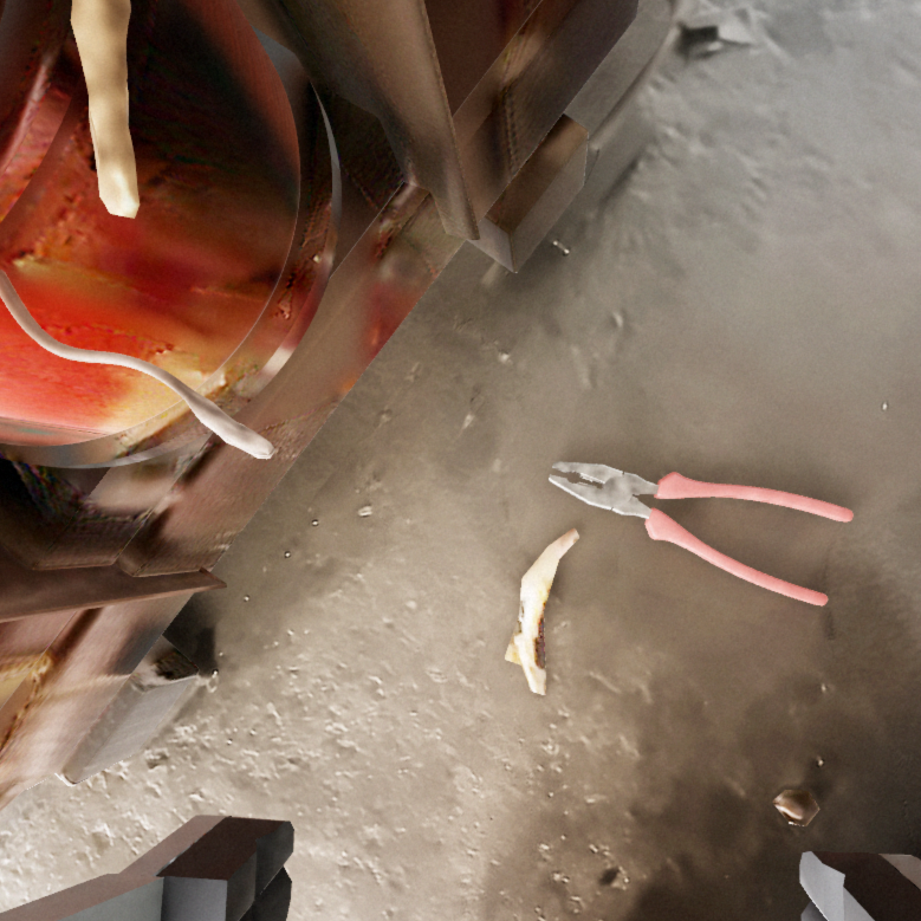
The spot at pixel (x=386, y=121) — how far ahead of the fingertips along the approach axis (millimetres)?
about 127 mm
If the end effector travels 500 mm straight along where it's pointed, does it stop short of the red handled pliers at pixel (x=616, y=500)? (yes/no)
no
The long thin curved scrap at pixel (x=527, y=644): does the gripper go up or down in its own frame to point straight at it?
down
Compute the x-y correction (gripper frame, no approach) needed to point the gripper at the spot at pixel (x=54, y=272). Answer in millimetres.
left: 134 mm, up: 128 mm
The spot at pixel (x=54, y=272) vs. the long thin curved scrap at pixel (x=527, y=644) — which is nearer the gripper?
the spot at pixel (x=54, y=272)
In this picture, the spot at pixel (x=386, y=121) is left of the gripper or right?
left
